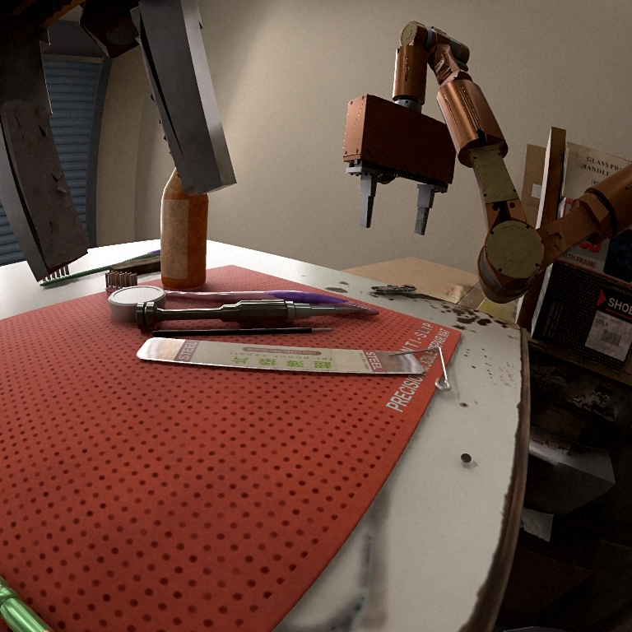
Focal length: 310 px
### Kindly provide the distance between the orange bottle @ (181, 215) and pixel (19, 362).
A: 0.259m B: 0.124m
B: 0.124m

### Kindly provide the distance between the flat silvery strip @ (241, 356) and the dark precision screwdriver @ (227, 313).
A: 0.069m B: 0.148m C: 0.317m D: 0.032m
D: 0.032m

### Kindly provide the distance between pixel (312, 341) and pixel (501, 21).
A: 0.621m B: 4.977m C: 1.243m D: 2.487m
C: 1.243m

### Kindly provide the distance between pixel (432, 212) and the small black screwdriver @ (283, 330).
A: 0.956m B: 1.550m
A: 0.956m

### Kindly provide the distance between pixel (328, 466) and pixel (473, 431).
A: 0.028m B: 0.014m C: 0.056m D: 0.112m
C: 0.056m

